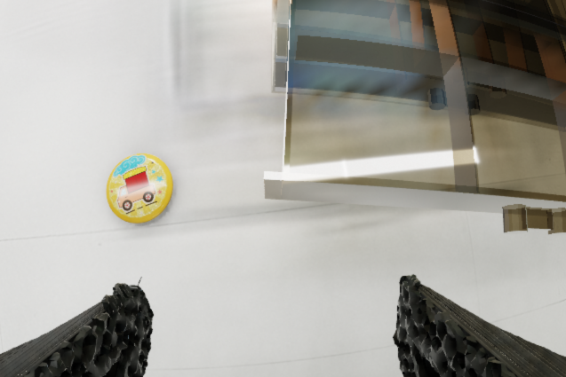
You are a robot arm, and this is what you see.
Query: Next target the translucent brown drawer box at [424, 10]: what gripper-frame move gets the fingertips there?
Result: The fingertips need to go 7.8cm to the right, 8.1cm up and 11.8cm forward.
Query: Does reaching pixel [148, 195] mean moving the hand left or right?
Result: Pixel [148, 195]? left.
Query: If the jaws kept going straight ahead, would they pass within 5cm of pixel [143, 153]? Answer yes or no.
Result: no
Query: How far forward must the end effector still travel before its fingertips come level with pixel [148, 195]?
Result: About 11.2cm, forward only.
Query: Is pixel [146, 192] beyond where the jaws end up after a 8.1cm advance along their pointing direction? Answer yes or no.
Result: yes
Query: From the tips of the fingers, how far is it to the round yellow cartoon badge?
Result: I'd put it at 14.2cm.
